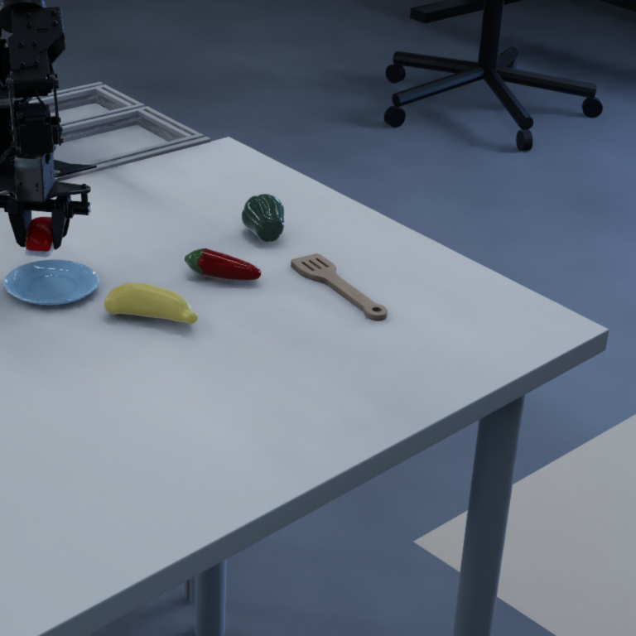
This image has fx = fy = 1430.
**Question:** How far is it from the yellow banana at column 127, row 301 over to the spot at pixel column 377, row 270?
**Answer:** It comes to 0.28 m.

**Question:** I'm checking: the spot at pixel column 377, row 270 further than 1.9 m from the camera?
**Answer:** No

**Question:** The brown wooden spatula at column 309, row 263 to the red chili pepper at column 201, row 261, how far?
**Answer:** Around 0.12 m.

**Question:** Estimate depth: the brown wooden spatula at column 309, row 263.
**Answer:** 1.51 m from the camera.

**Question:** Give the 3D distance separating the blue plate at column 34, row 281 and the green bell pepper at column 265, row 221.
**Answer:** Approximately 0.26 m.

